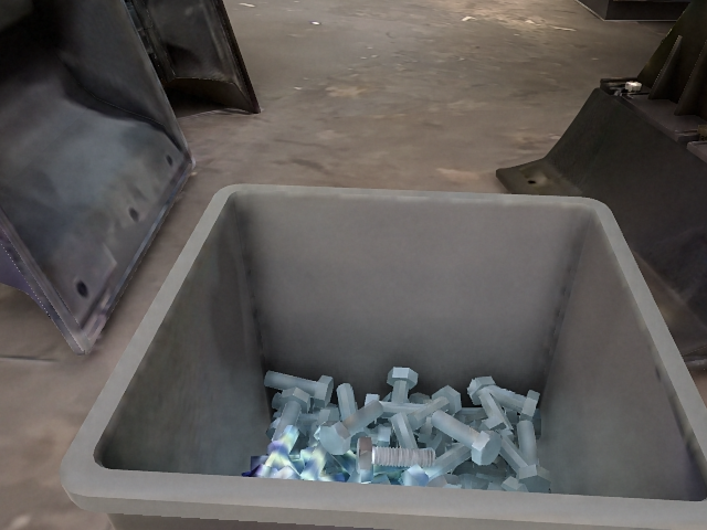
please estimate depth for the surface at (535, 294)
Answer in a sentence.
The estimated depth of the surface at (535, 294) from the camera is 23.6 centimeters.
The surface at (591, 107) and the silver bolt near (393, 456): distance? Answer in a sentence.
Measured in 3D, the distance from the surface at (591, 107) to the silver bolt near (393, 456) is 37.3 centimeters.
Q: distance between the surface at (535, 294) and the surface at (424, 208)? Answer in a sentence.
Going straight from the surface at (535, 294) to the surface at (424, 208) covers 5.0 centimeters.
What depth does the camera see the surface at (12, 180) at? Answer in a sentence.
The camera is separated from the surface at (12, 180) by 40.1 centimeters.
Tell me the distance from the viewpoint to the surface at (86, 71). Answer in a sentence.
From where the picture was taken, the surface at (86, 71) is about 50.4 centimeters away.
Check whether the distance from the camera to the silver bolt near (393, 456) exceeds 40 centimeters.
No.
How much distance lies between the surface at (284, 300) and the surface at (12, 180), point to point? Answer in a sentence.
The surface at (12, 180) lies at a distance from the surface at (284, 300) of about 23.7 centimeters.
